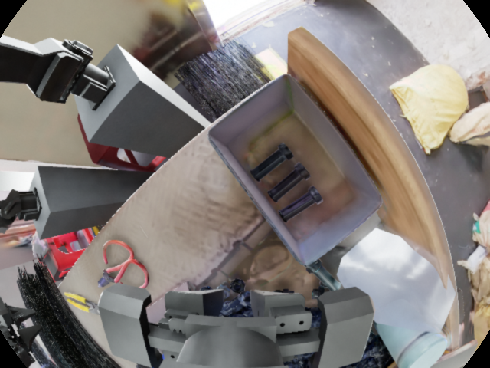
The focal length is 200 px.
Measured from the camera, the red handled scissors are 24.3 centimeters away.
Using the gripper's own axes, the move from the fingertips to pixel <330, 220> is 10.1 centimeters to the right, 7.4 centimeters up and 0.7 centimeters forward.
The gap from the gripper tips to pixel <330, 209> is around 13.4 centimeters.
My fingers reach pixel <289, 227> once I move 5.6 centimeters to the right, 6.8 centimeters up and 1.9 centimeters forward.
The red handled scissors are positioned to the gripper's left.
